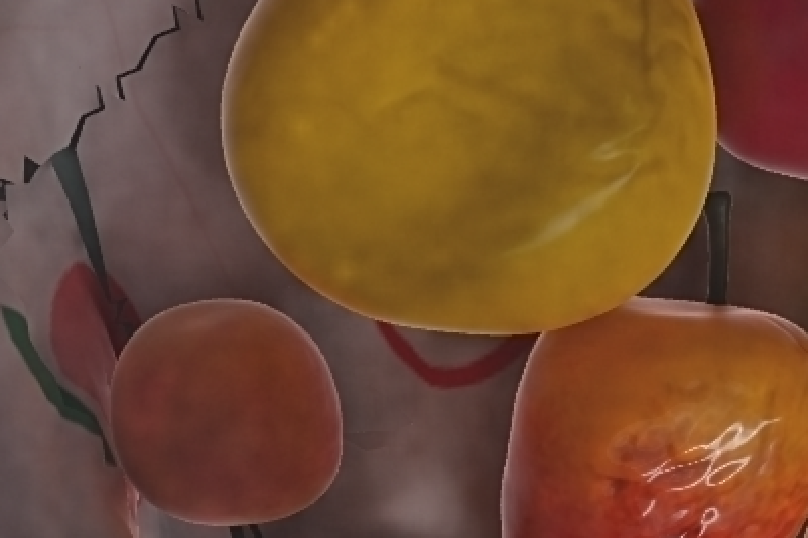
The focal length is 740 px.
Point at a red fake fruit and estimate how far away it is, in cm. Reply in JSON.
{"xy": [726, 440], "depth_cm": 8.2}
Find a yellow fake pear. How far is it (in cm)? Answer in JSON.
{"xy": [496, 182], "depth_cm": 7.4}
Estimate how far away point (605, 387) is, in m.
0.089
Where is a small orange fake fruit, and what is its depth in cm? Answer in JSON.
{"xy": [186, 375], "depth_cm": 10.6}
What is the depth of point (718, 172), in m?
0.114
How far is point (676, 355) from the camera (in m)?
0.086
